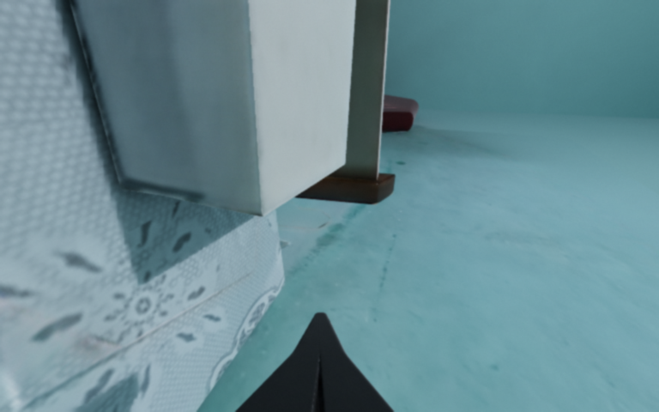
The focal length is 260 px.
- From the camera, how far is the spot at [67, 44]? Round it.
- 5 inches.
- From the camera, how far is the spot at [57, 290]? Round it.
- 5 inches.
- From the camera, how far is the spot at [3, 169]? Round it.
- 4 inches.
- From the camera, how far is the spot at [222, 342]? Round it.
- 10 inches.
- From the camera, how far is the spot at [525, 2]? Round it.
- 54 inches.
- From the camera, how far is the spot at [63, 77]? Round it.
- 5 inches.
